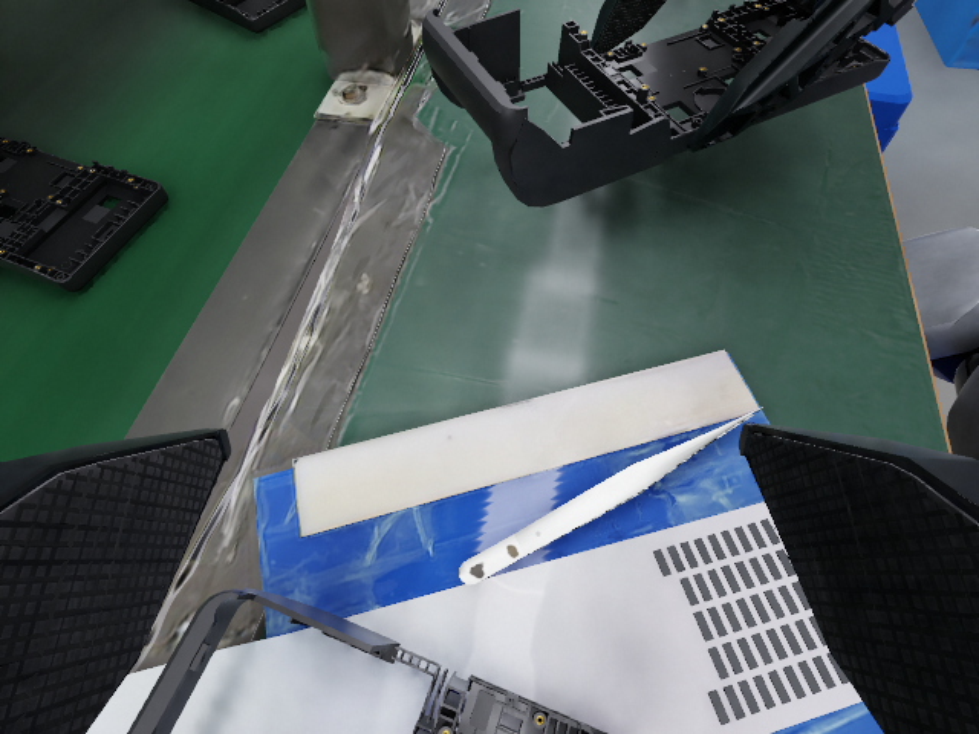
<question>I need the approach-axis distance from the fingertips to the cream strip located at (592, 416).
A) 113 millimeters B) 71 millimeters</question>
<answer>A)</answer>
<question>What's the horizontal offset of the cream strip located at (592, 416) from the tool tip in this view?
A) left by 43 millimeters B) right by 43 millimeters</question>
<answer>B)</answer>
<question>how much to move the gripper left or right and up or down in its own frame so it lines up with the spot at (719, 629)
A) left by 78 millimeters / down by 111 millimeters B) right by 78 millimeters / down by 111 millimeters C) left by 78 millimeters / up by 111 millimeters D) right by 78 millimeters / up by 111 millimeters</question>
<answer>B)</answer>
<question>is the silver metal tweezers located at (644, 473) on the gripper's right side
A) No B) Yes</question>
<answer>B)</answer>
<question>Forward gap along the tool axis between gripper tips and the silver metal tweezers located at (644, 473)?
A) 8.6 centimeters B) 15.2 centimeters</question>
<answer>A)</answer>
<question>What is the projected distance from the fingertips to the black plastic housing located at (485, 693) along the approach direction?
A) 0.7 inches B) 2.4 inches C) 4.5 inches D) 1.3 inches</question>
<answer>D)</answer>
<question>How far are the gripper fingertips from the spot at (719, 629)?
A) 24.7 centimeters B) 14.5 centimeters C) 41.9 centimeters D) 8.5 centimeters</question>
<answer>B)</answer>
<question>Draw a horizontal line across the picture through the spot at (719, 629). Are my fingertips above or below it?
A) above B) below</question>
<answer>A)</answer>
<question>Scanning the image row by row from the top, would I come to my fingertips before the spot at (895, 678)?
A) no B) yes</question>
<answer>B)</answer>
